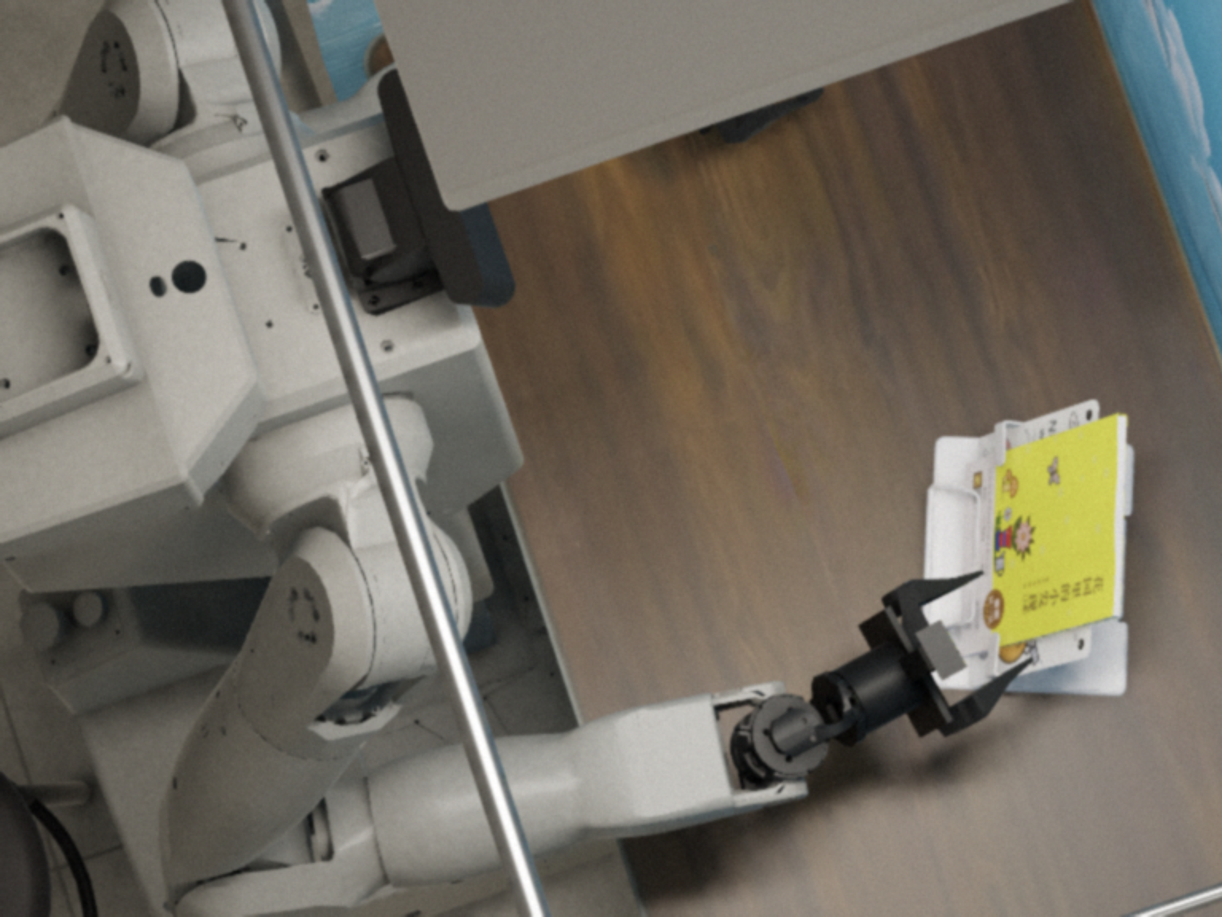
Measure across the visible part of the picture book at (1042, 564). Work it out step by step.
Real span: about 16.4 cm
Endpoints: (1040, 638), (1046, 438)
Span in the image = sqrt((1046 - 1040)^2 + (638 - 438)^2) = 200 px
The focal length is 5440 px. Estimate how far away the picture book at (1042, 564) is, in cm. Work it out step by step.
Distance from the camera = focal length * real span / span in the image = 5440 * 16.4 / 200 = 446.1 cm
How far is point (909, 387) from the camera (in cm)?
452.9
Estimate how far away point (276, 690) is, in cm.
392.2
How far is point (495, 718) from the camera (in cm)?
496.7
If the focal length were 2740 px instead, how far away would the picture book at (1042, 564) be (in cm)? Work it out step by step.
Distance from the camera = focal length * real span / span in the image = 2740 * 16.4 / 200 = 224.7 cm
